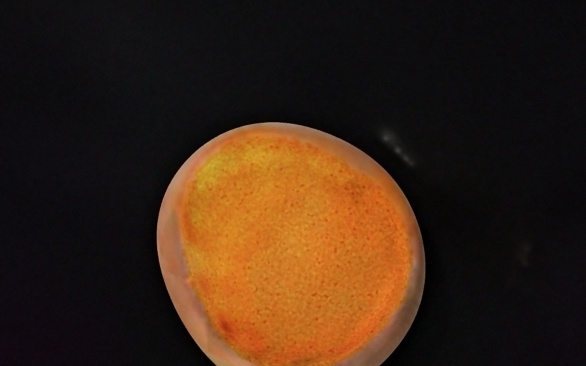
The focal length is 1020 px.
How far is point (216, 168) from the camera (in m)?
0.381
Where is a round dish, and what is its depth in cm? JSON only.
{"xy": [253, 256], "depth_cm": 38.3}
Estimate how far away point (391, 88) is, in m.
0.406
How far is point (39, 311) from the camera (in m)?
0.382
